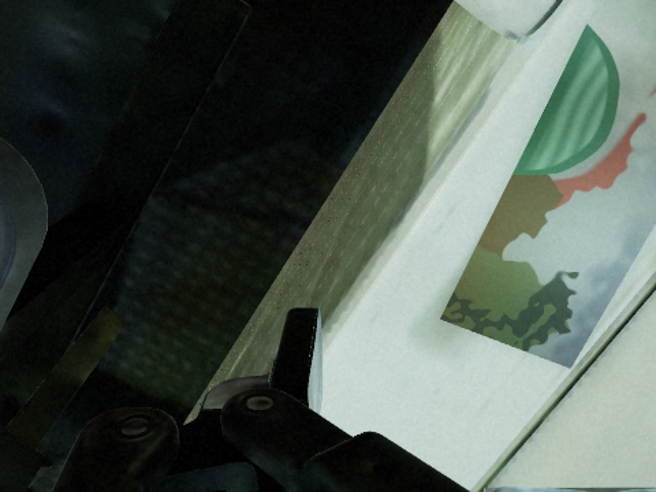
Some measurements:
| the printed paper at pixel (607, 174) z distance from camera | 0.324 m |
| distance camera to point (592, 274) | 0.342 m |
| distance from camera to point (555, 361) | 0.360 m |
